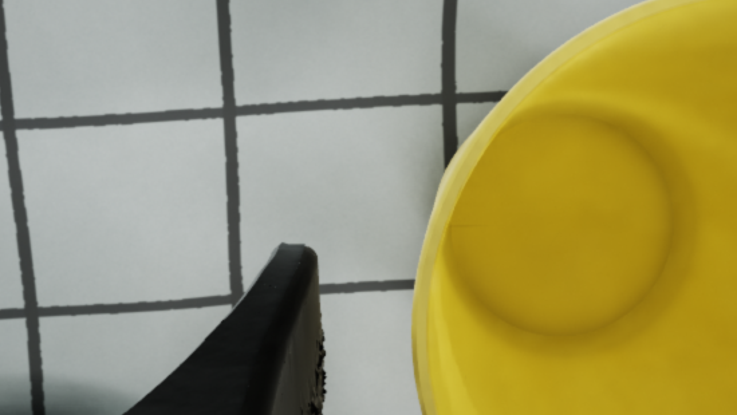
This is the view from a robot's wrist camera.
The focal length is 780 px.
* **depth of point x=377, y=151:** 16.5 centimetres
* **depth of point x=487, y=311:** 16.6 centimetres
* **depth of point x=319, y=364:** 10.5 centimetres
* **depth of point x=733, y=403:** 13.0 centimetres
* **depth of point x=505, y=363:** 15.0 centimetres
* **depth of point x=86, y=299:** 16.7 centimetres
